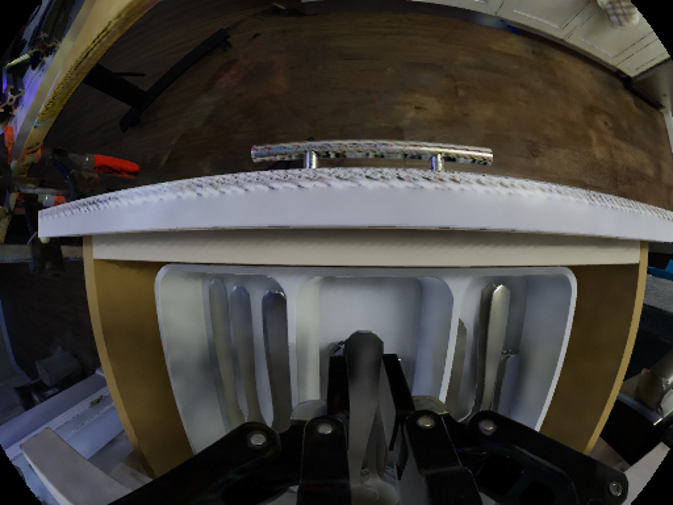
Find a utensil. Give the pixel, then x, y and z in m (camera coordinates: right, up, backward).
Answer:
[254,410], at (-0.073, -0.141, -0.202)

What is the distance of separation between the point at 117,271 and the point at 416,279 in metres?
0.214

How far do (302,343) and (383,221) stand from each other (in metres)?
0.107

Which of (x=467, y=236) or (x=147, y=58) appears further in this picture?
(x=147, y=58)

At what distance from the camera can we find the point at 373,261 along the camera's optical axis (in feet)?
0.346

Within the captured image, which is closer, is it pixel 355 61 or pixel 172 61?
pixel 355 61

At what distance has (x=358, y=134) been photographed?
0.902m

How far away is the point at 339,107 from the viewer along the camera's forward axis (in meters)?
0.899

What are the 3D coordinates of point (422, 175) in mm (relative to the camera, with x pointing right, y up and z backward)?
(27, 24, -79)

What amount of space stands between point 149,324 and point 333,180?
0.634 ft

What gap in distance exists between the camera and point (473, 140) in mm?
863

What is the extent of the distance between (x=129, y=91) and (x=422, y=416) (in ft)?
4.347

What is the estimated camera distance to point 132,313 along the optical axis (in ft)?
0.508

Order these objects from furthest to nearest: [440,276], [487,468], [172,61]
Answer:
[172,61] → [440,276] → [487,468]

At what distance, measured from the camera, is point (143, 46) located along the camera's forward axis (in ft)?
3.119

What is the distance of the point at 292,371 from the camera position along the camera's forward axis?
147 mm

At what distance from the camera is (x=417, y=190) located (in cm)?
8.0

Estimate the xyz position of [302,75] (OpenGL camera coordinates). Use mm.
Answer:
(-134, 707, -900)
